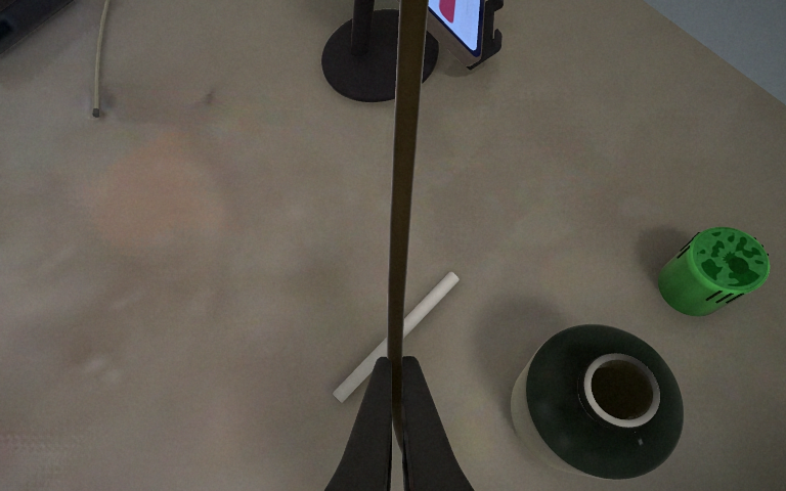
### how far the white stick located at [417, 312] from gripper fingers
I need it in centimeters. Number only.
17.3

### How much lateral travel brings the tool tip in line with the dark green bottle located at [585, 383] (centimeters)? Number only. Positive means left.
-6.8

### Estimate the left/right move needed to align the gripper with the green cap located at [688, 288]. I need it in centimeters. Number only. Count left as positive.
-15.7

### How far forward until the jaws are level with the dark green bottle located at [585, 383] (centimeters)? Number only.
2.8

### If we only count the gripper's forward direction, how far is the green cap from the fingertips (centimeters)? Number only.
10.7

